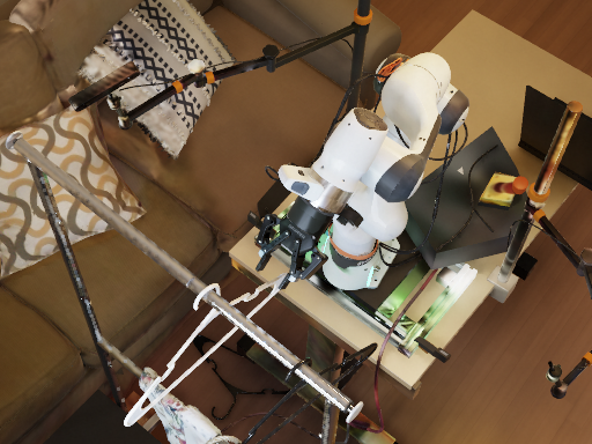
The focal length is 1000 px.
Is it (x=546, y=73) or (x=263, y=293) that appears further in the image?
(x=263, y=293)

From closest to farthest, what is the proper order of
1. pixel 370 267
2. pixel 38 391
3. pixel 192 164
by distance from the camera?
pixel 370 267 → pixel 38 391 → pixel 192 164

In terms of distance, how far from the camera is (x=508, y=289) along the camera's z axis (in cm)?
270.0

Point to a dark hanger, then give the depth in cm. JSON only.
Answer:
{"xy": [367, 354], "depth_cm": 182.2}

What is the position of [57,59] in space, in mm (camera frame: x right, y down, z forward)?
(-719, -489, 3008)

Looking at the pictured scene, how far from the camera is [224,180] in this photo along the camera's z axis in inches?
126.01

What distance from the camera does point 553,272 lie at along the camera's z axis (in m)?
3.570

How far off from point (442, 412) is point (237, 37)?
1.471 m

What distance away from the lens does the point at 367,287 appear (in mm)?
2629

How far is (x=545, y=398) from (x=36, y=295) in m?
1.676

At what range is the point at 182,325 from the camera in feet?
11.165

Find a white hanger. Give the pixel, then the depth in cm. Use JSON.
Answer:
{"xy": [134, 411], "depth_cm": 171.7}

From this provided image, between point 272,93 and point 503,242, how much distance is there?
109.7 cm

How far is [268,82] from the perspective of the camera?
341.4 cm

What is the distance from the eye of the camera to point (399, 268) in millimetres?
2664

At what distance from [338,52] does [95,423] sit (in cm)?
146.0

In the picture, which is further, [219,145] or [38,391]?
[219,145]

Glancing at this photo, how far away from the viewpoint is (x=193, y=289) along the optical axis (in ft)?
5.415

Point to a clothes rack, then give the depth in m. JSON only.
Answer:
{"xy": [36, 161], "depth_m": 1.772}

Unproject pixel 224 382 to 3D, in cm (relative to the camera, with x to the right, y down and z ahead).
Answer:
(-23.6, 53.1, 331.1)
